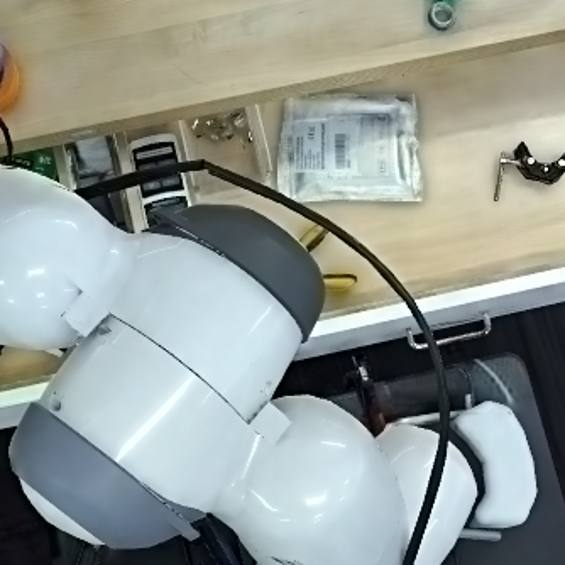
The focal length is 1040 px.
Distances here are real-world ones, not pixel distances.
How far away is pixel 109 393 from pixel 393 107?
92.9 centimetres

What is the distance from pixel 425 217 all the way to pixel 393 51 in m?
0.227

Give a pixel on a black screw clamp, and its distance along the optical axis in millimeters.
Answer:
(554, 170), 1384 millimeters

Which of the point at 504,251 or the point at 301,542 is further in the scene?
the point at 504,251

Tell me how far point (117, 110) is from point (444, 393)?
719 mm

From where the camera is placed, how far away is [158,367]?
1.839 feet

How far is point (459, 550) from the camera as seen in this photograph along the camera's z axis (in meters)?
1.233

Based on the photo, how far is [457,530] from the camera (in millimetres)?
845

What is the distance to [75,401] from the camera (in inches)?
22.11

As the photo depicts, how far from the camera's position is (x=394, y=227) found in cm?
137.8

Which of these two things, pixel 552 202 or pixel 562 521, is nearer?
pixel 562 521

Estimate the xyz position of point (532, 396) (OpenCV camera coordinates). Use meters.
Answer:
(0.306, 0.140, 1.289)

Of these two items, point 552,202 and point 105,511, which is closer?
point 105,511

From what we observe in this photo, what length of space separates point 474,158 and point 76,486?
976mm

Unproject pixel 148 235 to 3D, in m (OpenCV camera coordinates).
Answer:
(-0.079, -0.027, 0.608)

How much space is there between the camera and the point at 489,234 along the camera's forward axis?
138.1 cm

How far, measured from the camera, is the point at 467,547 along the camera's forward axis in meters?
1.234

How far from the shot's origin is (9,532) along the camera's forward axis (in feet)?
6.400

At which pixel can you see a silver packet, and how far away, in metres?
(315, 139), 1.393 metres
